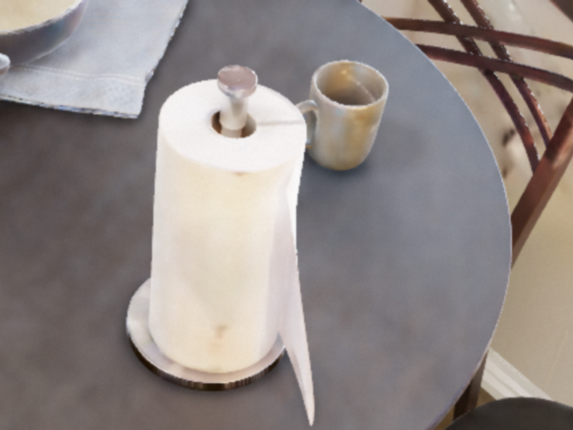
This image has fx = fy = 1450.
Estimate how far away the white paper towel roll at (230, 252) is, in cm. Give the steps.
True size ≈ 13.7 cm
Opposite edges: (152, 255), (296, 251)
Apparent size = √((296 − 152)² + (255 − 251)²) = 144 px
Distance from the camera = focal length × true size / apparent size = 1450 × 13.7 / 144 = 138.0 cm
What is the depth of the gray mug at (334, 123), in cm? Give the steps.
True size ≈ 12.7 cm
Opposite edges: (322, 166), (353, 61)
Apparent size = √((353 − 322)² + (166 − 61)²) = 109 px
Distance from the camera = focal length × true size / apparent size = 1450 × 12.7 / 109 = 168.9 cm
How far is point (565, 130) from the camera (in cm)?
189.5
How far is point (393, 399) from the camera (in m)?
1.490
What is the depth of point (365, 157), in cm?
171.9
